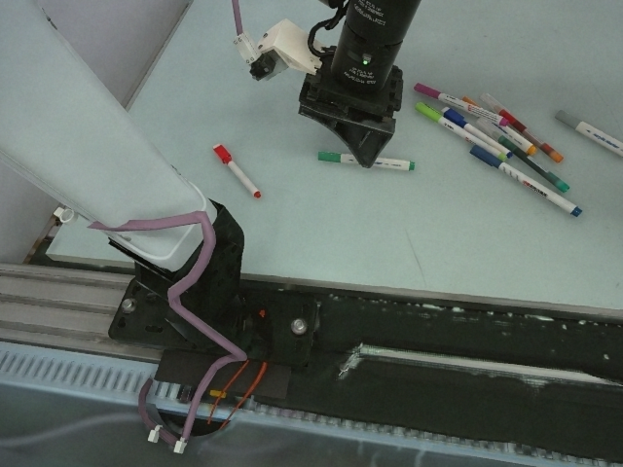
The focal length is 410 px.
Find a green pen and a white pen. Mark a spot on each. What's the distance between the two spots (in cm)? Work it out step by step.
Green pen: pixel (549, 177), depth ≈ 47.6 cm
White pen: pixel (396, 164), depth ≈ 51.1 cm
Gap across the image ≈ 17.1 cm
Depth gap = 51.1 - 47.6 = 3.5 cm
Distance = sqrt(gap across the image^2 + depth gap^2) = sqrt(17.1^2 + 3.5^2) = 17.5 cm
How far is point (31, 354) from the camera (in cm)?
42.5
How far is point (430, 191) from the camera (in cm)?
49.3
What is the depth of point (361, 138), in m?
0.455
